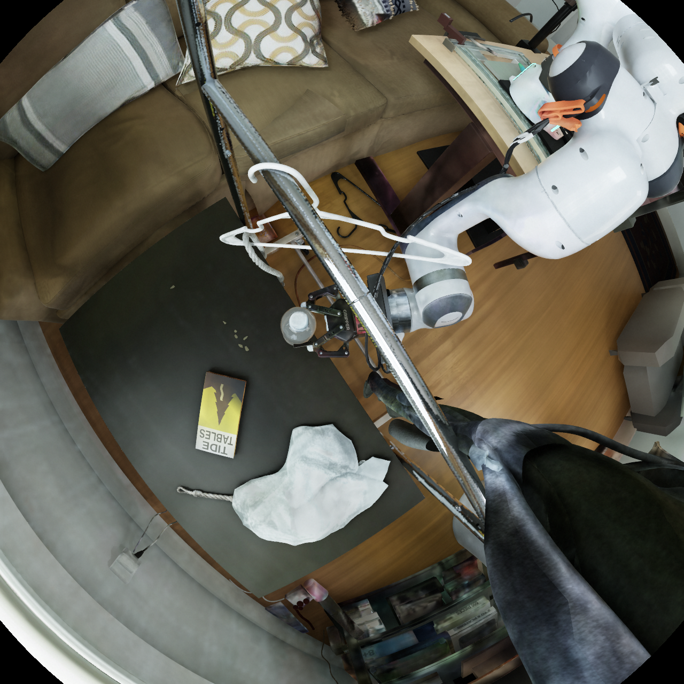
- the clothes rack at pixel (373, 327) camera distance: 255mm
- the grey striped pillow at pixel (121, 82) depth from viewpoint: 487mm
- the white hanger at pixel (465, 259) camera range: 386mm
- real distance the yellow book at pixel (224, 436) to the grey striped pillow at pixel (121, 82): 1061mm
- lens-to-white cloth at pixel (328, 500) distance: 614mm
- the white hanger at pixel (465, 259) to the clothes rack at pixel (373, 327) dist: 219mm
